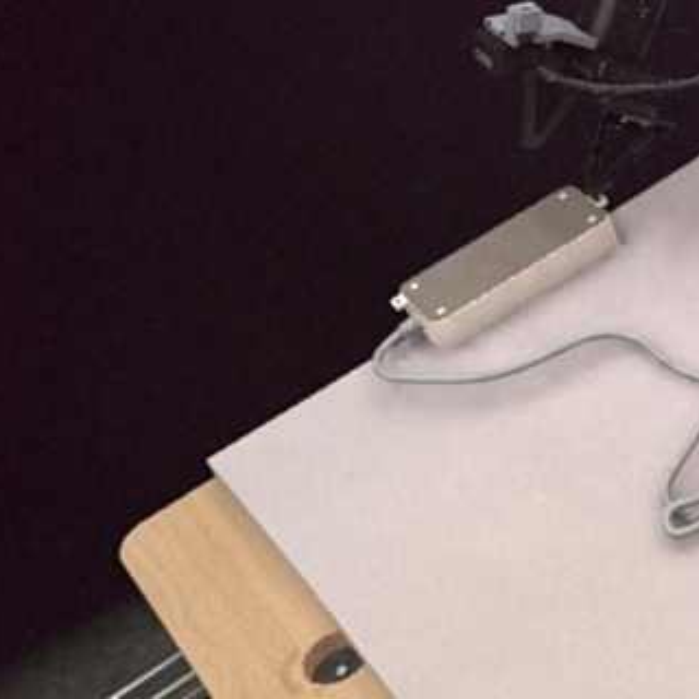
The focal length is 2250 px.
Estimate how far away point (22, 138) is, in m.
2.340
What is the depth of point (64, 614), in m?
2.625
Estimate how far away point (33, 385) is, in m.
2.448
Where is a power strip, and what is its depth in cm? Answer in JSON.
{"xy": [507, 280], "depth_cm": 171.9}
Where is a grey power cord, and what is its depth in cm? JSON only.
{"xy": [427, 378], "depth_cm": 165.9}
